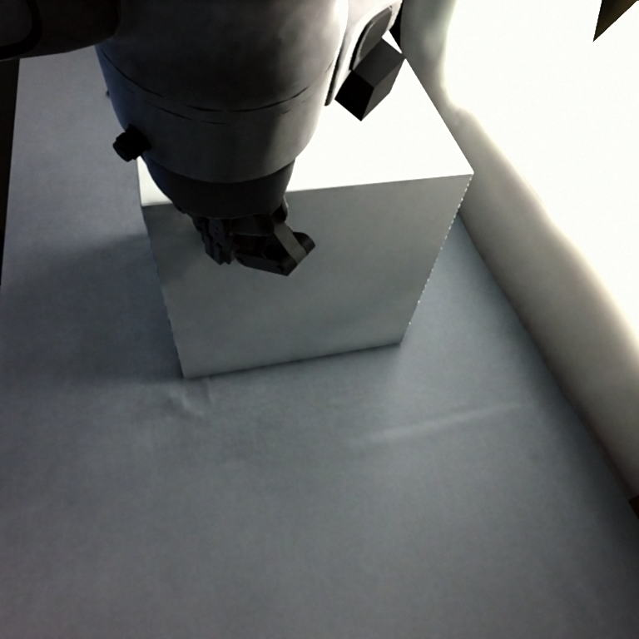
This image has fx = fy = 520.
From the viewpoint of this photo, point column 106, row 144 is 0.757 meters away.
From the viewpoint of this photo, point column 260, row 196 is 0.246 meters away.
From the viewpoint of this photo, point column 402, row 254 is 0.468 meters away.
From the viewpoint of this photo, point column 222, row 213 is 0.250 meters away.
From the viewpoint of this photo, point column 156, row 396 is 0.543 meters away.
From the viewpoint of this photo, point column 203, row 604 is 0.441 meters away.
